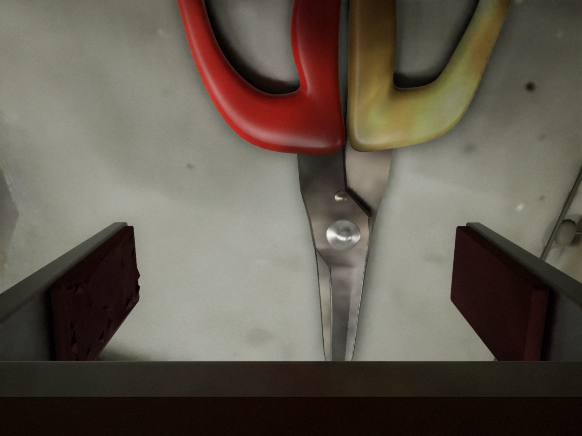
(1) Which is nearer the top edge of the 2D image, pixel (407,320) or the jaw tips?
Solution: The jaw tips are nearer the top of the 2D image than pixel (407,320).
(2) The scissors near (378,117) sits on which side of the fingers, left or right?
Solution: Hmm, right.
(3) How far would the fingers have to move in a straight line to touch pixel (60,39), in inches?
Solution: Estimated at 4 inches.
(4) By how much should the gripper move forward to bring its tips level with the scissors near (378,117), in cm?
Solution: About 2 centimeters.
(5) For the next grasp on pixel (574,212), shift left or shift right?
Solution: The answer is right.
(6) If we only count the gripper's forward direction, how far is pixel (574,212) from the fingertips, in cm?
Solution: 4 centimeters ahead.
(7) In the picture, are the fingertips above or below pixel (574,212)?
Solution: The fingertips appear below pixel (574,212) in the picture.
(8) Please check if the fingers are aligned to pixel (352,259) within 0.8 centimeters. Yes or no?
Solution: no
